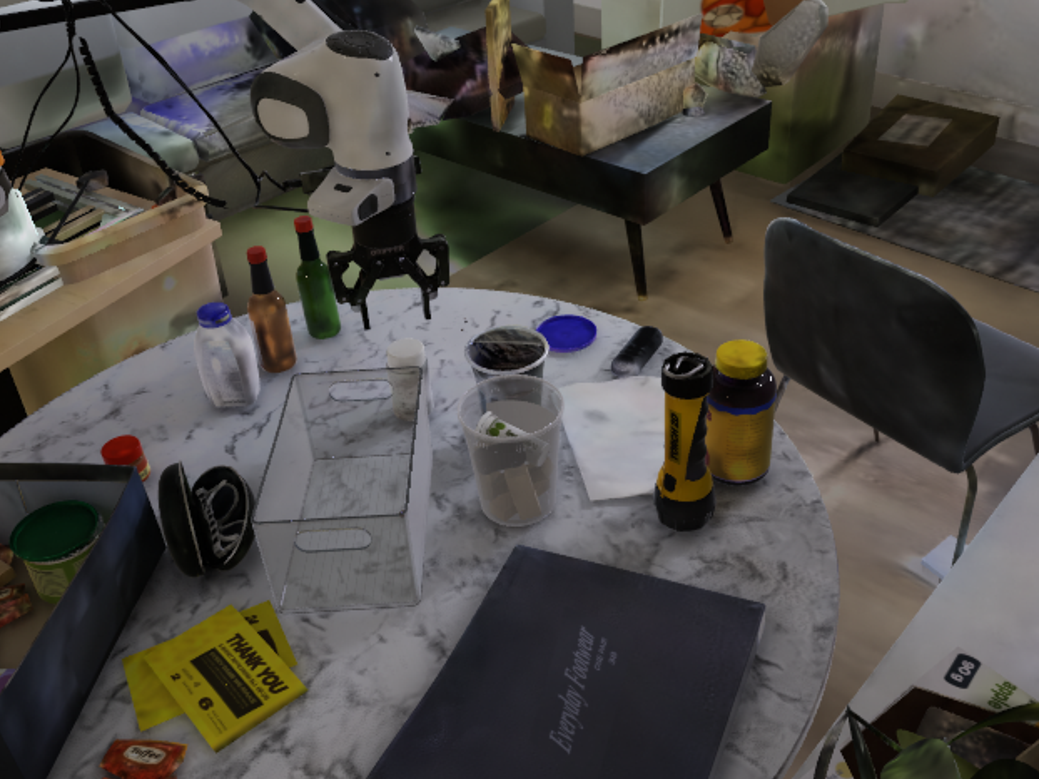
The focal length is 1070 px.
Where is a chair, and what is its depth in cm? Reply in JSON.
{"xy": [911, 350], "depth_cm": 157.1}
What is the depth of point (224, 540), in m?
1.153
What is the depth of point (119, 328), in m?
1.665
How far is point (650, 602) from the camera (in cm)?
104.6
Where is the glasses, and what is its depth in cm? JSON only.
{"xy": [226, 539], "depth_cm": 115.3}
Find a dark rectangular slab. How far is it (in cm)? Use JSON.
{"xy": [623, 761], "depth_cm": 89.9}
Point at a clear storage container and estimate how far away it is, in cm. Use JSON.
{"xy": [323, 452], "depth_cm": 129.3}
